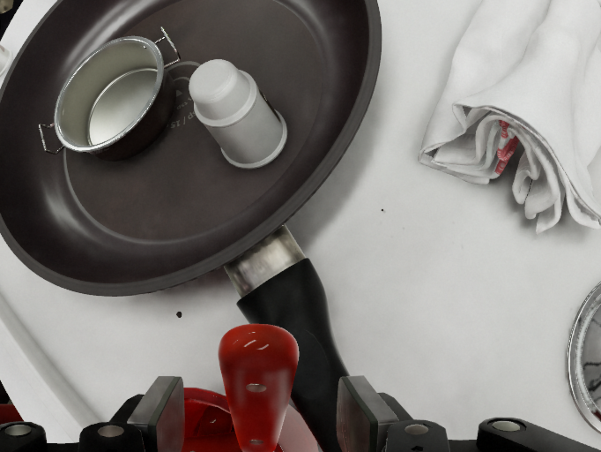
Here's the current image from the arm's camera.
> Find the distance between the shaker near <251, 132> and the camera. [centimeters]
Approximately 24.9 centimeters
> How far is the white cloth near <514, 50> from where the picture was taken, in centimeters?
Approximately 24.7 centimeters
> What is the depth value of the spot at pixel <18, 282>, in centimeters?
Approximately 31.0 centimeters
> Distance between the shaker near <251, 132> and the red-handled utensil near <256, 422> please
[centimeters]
Approximately 17.0 centimeters
